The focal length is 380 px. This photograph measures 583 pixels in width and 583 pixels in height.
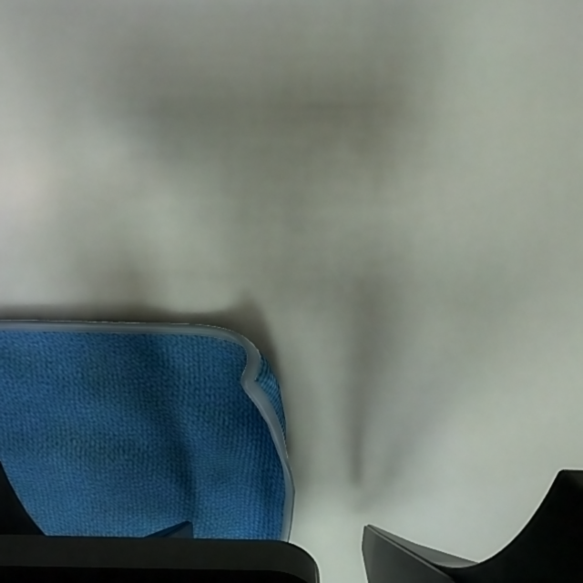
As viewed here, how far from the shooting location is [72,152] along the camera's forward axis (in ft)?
0.374

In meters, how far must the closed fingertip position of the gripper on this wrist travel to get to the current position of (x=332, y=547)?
0.037

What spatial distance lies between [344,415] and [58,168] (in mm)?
127

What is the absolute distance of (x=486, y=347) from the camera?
0.437 ft

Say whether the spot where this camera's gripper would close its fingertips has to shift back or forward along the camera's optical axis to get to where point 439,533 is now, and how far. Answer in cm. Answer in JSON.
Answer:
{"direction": "forward", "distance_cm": 1.8}

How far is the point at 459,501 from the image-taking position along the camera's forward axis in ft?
0.506

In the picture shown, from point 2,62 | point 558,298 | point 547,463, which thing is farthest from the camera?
point 547,463

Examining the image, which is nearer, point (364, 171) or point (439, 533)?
point (364, 171)

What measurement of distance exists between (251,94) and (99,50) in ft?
0.143

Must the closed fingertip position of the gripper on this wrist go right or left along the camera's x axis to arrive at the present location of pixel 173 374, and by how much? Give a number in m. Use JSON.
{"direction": "left", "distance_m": 0.037}

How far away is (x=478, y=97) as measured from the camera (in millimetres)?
109

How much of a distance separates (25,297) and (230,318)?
7.0 centimetres

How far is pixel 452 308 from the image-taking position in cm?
12.9

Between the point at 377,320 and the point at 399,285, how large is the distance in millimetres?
14

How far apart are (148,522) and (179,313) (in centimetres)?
8.8

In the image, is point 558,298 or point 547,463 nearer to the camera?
point 558,298

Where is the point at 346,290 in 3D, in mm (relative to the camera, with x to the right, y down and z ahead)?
(18, 0, 127)

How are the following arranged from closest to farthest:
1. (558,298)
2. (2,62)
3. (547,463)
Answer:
1. (2,62)
2. (558,298)
3. (547,463)

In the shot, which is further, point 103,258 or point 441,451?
point 441,451

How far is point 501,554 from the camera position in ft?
0.198

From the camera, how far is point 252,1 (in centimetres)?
10.2

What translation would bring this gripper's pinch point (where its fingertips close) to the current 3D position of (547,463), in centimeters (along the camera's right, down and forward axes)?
(10.5, -2.3, 0.7)

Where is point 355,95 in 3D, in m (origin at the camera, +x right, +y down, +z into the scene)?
(0.018, -0.056, 0.109)

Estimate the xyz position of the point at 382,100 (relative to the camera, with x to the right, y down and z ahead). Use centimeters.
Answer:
(2.6, -5.5, 10.9)

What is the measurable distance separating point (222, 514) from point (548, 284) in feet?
0.487

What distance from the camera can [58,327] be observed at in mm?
126

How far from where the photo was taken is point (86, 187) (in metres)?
0.117
